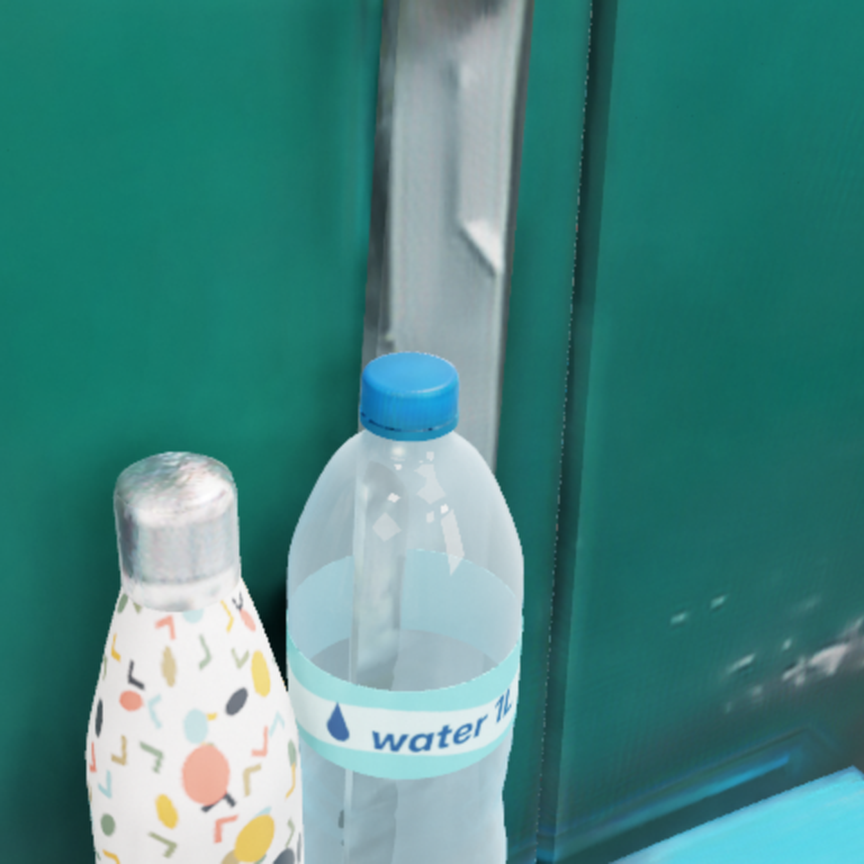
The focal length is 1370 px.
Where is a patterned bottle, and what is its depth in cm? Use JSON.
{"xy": [218, 724], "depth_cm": 40.9}
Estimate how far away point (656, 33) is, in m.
0.46
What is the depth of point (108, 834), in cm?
43.0
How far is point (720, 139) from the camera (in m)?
0.50
